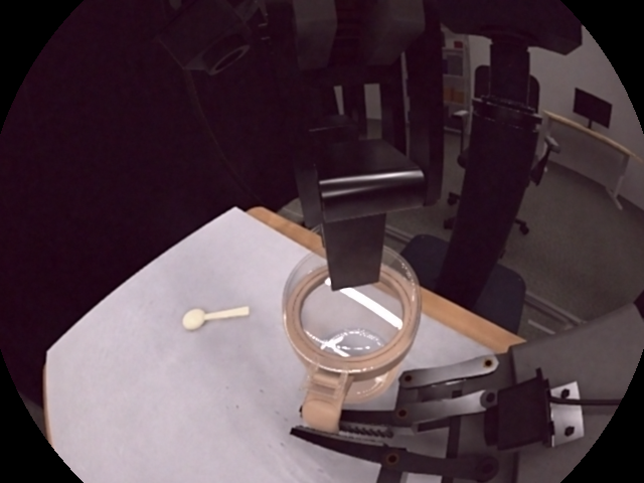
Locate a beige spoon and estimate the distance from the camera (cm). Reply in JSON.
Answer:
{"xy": [190, 318], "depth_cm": 23.3}

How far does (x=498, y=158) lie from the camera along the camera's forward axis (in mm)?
331

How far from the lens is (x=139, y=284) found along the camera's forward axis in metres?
0.30

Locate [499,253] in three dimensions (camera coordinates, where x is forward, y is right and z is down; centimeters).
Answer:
(45.9, 43.6, 2.8)

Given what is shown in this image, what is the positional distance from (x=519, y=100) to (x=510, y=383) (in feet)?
1.53

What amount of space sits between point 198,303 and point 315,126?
26.0 centimetres

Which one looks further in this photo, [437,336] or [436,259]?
[436,259]

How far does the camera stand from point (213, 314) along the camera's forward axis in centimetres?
24.2

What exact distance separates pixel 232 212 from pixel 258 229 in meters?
0.10

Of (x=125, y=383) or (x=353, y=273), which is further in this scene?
(x=125, y=383)

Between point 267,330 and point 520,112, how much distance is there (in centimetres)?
50.8

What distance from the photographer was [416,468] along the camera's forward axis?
0.199 feet

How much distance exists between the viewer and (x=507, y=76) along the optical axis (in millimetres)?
250

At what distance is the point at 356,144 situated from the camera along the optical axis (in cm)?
6.6

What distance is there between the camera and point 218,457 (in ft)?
0.40

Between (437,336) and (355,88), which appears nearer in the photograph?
(355,88)

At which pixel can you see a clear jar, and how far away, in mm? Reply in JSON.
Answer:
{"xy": [327, 331], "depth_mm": 101}

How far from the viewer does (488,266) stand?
481 millimetres

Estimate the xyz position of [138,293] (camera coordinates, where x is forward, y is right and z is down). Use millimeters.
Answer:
(281, -288, 81)
